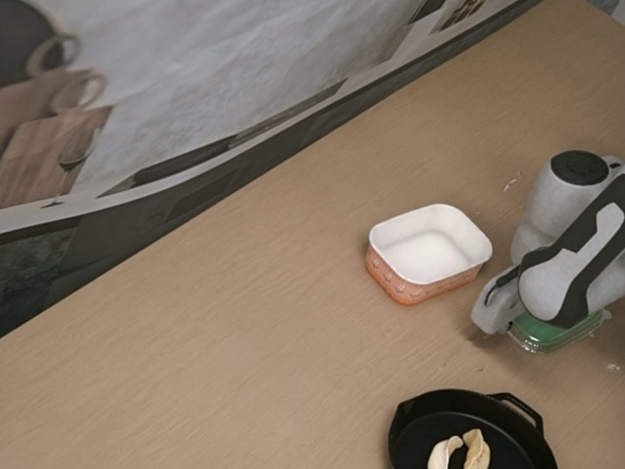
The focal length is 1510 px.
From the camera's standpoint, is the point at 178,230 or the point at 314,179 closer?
the point at 178,230

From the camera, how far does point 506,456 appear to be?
185.7 cm

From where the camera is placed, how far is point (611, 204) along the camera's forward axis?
1.63m

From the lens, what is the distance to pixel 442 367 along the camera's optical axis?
1.94m

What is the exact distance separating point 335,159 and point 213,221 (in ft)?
0.81

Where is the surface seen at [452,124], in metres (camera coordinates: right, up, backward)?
(0.215, 0.168, -2.316)

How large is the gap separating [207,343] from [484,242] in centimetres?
43.1

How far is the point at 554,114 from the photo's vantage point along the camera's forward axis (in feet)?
7.88

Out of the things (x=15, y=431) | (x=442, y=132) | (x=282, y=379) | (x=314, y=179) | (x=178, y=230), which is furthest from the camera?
(x=442, y=132)

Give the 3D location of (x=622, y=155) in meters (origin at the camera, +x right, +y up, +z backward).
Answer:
(0.485, 0.124, -2.371)

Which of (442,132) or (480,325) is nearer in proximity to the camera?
(480,325)

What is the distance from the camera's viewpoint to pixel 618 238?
5.366 ft

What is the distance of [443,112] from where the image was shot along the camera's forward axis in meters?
2.33

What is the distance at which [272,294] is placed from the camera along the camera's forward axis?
1960 mm

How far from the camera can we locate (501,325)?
6.329ft

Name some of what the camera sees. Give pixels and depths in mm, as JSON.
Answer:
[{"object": "food container", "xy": [429, 242], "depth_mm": 2096}, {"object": "pale dumpling", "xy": [437, 461], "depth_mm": 1796}, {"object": "browned dumpling", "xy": [481, 464], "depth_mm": 1814}]

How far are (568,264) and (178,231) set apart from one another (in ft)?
1.81

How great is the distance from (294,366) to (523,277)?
317 mm
